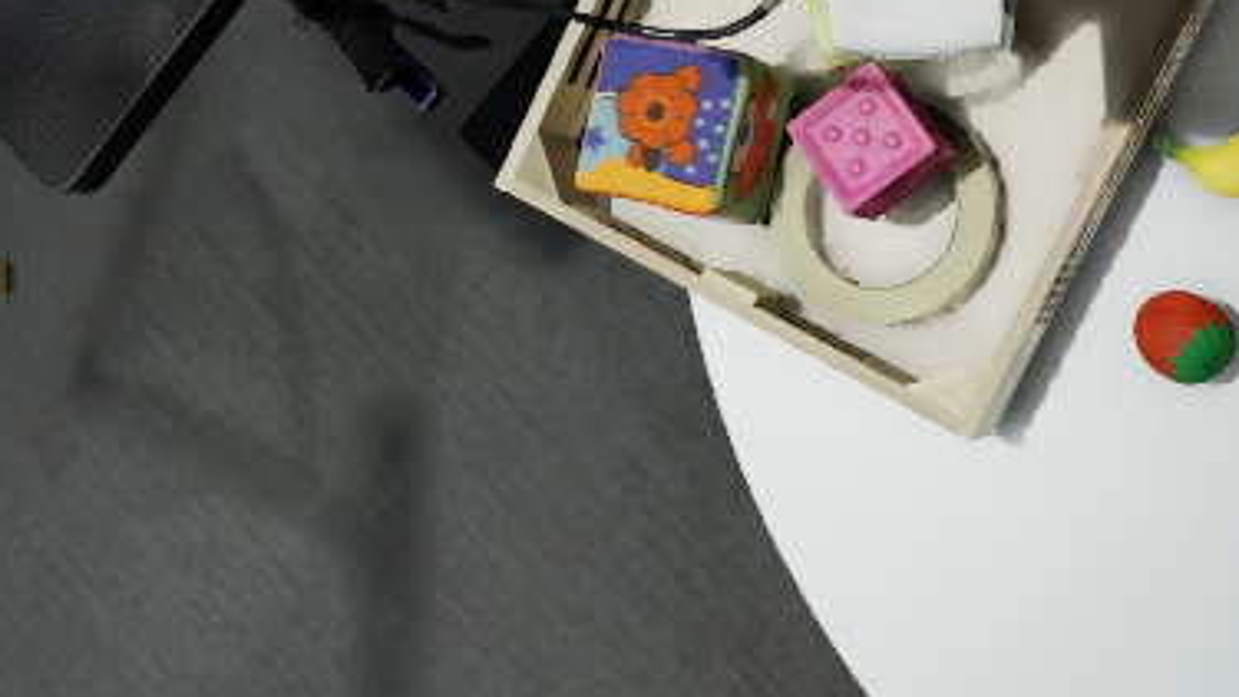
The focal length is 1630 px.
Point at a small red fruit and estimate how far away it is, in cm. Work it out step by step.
Location: (1201, 355)
Endpoints: (1146, 297), (1222, 373)
Size in pixels = √((1222 − 1146)² + (373 − 297)²) = 107 px
Actual size ≈ 4.9 cm
Distance = focal length × actual size / size in pixels = 1630 × 4.9 / 107 = 74.6 cm
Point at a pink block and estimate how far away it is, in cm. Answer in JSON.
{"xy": [873, 163], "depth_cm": 76.1}
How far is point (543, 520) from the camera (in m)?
1.691
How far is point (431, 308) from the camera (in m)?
1.741
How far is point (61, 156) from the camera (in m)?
0.958
